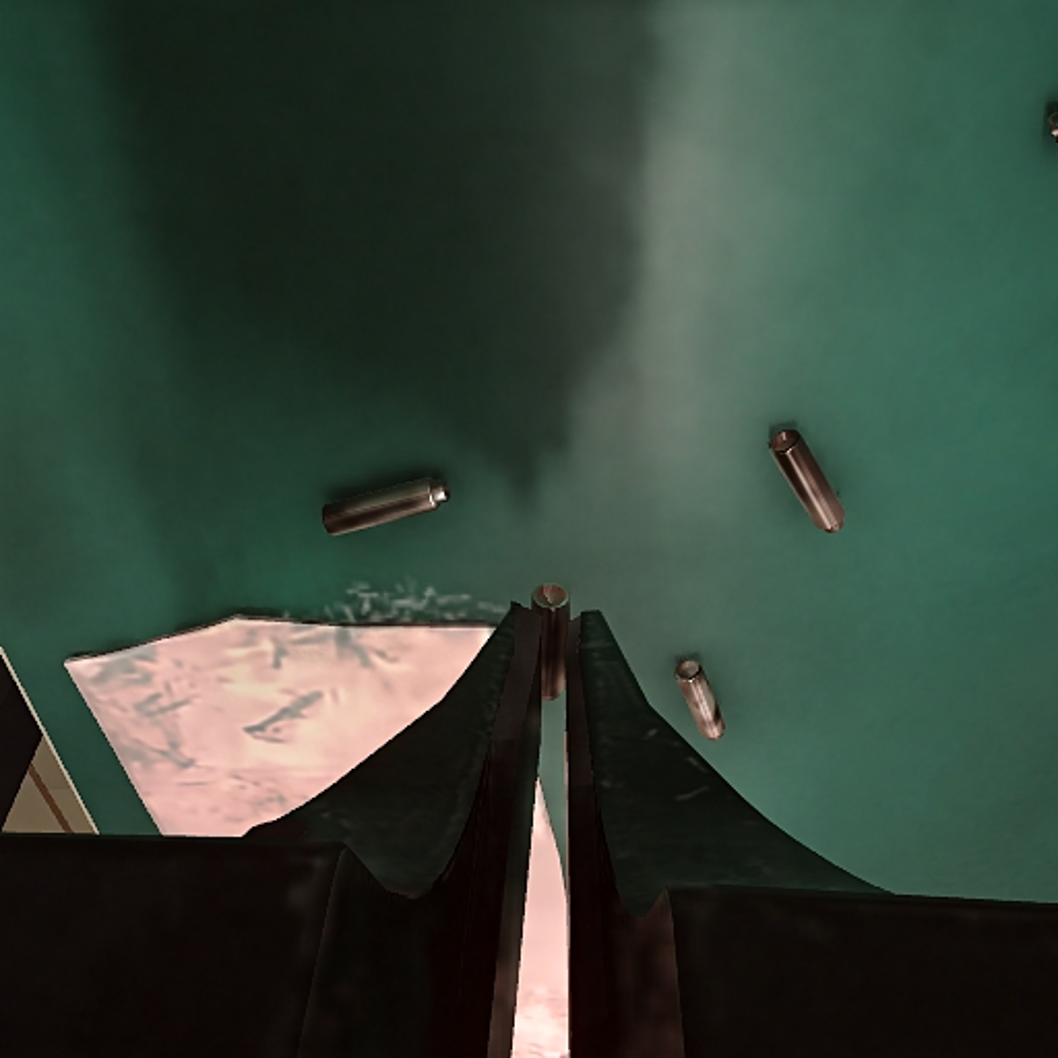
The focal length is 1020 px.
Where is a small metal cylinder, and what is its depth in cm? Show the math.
Pixel: (406, 499)
Edge pixels: (322, 522), (448, 489)
Apparent size = sqrt((448 - 322)^2 + (522 - 489)^2) = 130 px
Physical size ≈ 2.1 cm
Distance from the camera = focal length * physical size / apparent size = 1020 * 2.1 / 130 = 16.5 cm
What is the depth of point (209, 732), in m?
0.208
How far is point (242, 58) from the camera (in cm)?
12.5
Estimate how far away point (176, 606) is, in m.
0.187
